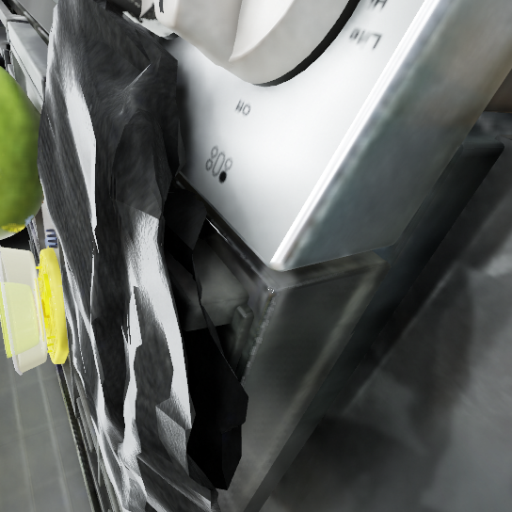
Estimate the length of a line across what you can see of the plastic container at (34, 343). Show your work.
Real span ≈ 16.8 cm
Opposite edges: (16, 249), (35, 366)
Apparent span = √((35 − 16)² + (366 − 249)²) = 119 px
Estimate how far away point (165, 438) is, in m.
0.134
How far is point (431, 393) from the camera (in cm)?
15.7
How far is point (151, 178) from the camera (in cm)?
11.4
